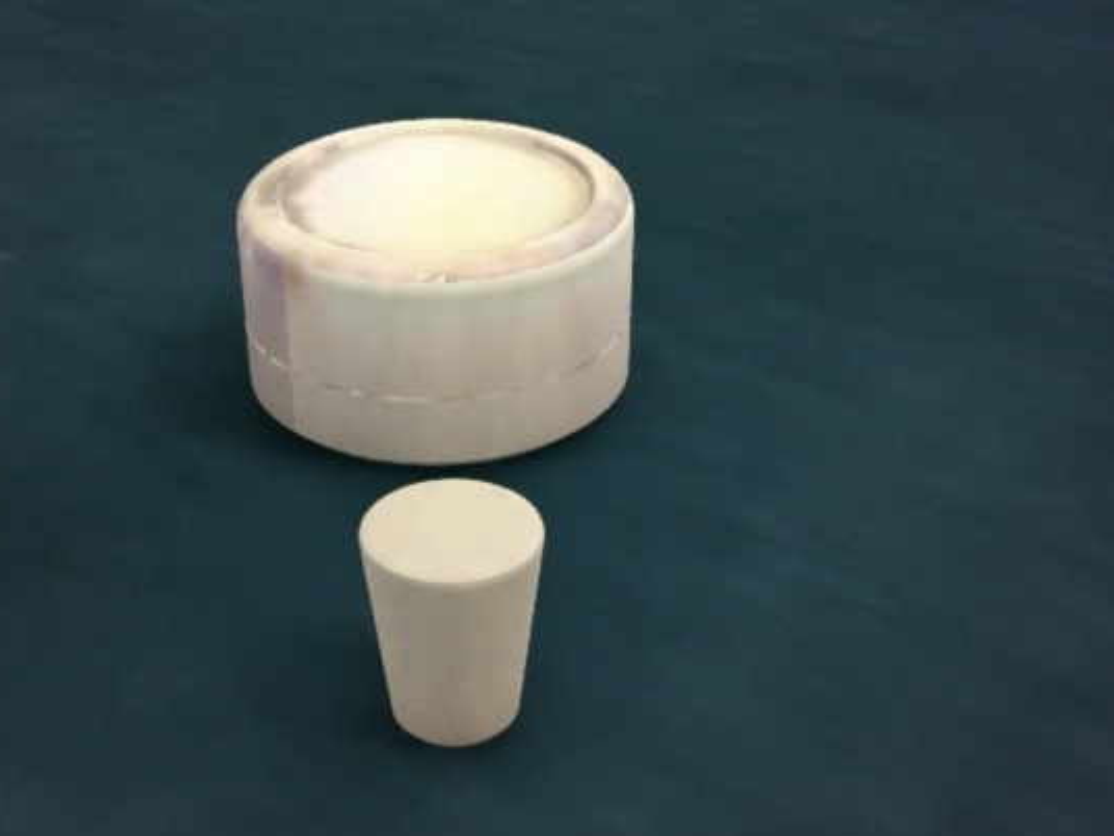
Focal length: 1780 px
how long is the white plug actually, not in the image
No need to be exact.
0.03 metres
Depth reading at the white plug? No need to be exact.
0.19 metres
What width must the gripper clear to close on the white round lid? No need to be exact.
0.06 metres
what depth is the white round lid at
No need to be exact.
0.25 metres
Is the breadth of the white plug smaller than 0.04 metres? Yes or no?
yes
